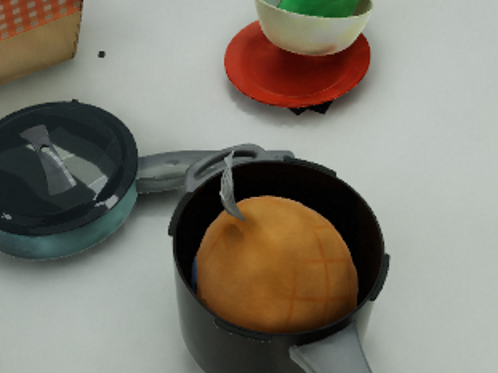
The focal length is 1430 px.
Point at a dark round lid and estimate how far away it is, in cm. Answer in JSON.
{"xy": [47, 159], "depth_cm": 88.2}
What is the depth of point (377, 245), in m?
0.772
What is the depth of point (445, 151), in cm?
91.1
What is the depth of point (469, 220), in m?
0.869
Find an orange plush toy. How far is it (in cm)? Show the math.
Pixel: (257, 282)
Edge pixels: (227, 320), (308, 208)
Apparent size = sqrt((308 - 227)**2 + (320 - 208)**2) = 138 px
Physical size ~ 7.2 cm
Depth = focal length * physical size / apparent size = 1430 * 7.2 / 138 = 74.6 cm
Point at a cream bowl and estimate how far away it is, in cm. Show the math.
Pixel: (319, 31)
Edge pixels: (254, 7), (361, 30)
Apparent size = sqrt((361 - 254)**2 + (30 - 7)**2) = 109 px
Physical size ~ 7.2 cm
Depth = focal length * physical size / apparent size = 1430 * 7.2 / 109 = 94.5 cm
